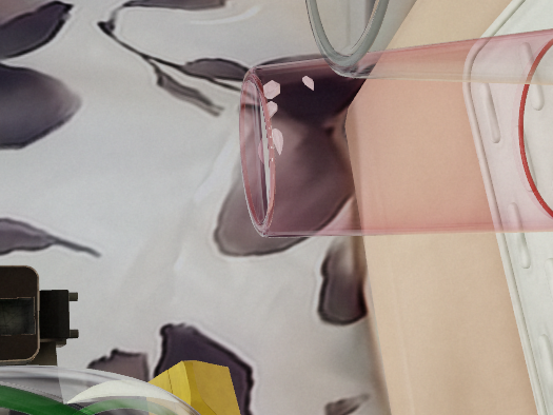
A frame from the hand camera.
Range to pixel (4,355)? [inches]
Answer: around 11.1 inches
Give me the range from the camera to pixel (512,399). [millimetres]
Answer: around 374 millimetres
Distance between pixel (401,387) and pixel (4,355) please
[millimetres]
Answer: around 334 millimetres
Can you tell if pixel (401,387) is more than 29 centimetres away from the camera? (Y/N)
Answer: Y
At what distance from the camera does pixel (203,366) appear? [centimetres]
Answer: around 23.9 centimetres
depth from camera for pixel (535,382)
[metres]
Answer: around 0.342 metres
